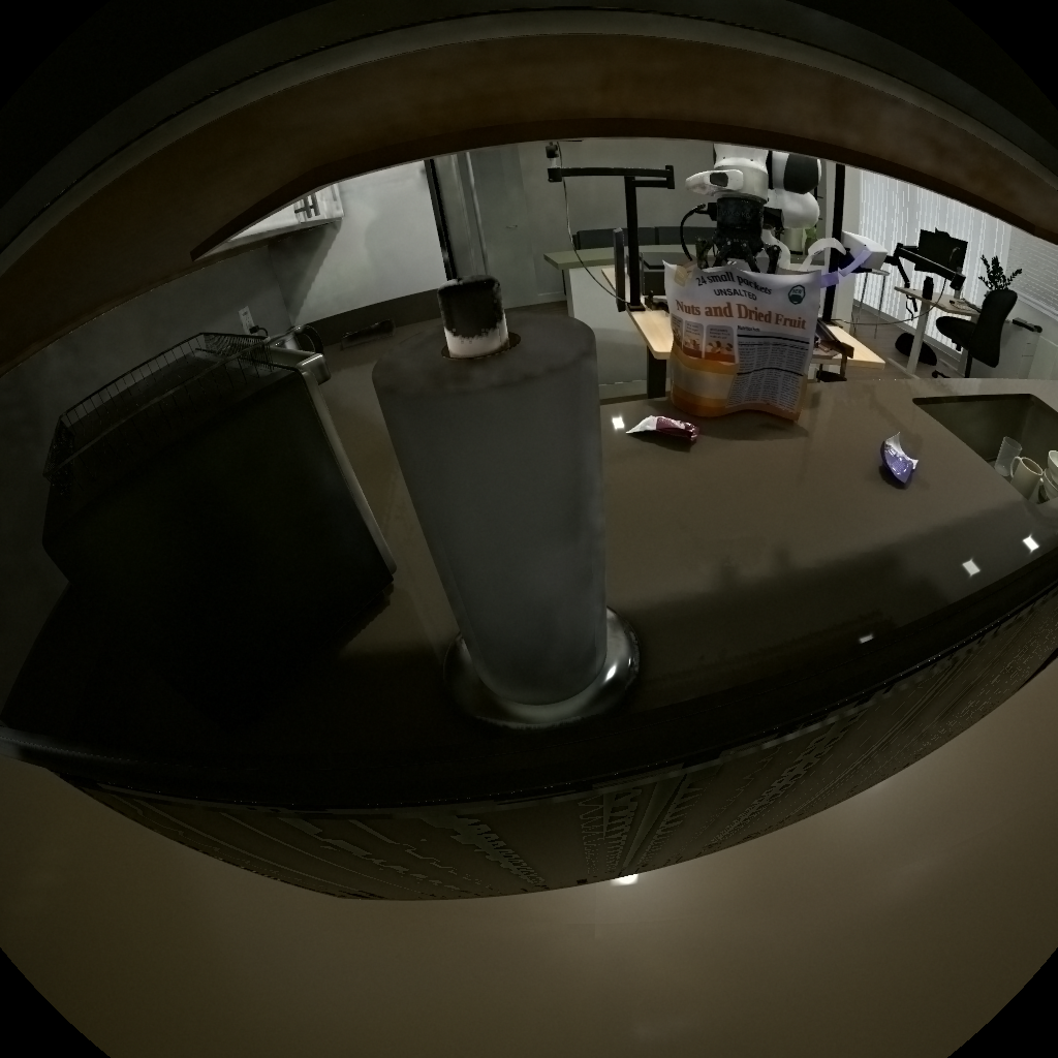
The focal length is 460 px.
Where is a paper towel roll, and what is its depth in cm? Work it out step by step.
Pixel: (499, 565)
Opposite edges: (416, 515), (604, 503)
Size in the image = sqrt((604 - 416)^2 + (515 - 503)^2) = 188 px
Physical size ≈ 11.4 cm
Depth = focal length * physical size / size in the image = 460 * 11.4 / 188 = 27.9 cm
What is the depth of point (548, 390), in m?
0.21
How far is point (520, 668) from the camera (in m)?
0.34
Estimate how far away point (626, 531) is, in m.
0.56
